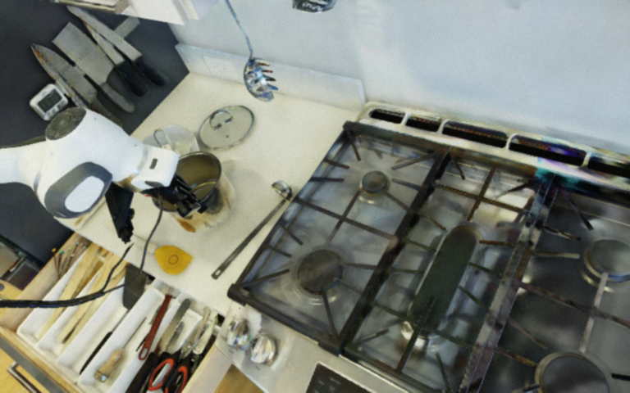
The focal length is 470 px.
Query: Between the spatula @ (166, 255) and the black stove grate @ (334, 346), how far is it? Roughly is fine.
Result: about 50cm
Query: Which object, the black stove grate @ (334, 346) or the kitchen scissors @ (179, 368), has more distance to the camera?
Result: the kitchen scissors
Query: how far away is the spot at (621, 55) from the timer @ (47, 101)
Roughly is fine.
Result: about 126cm
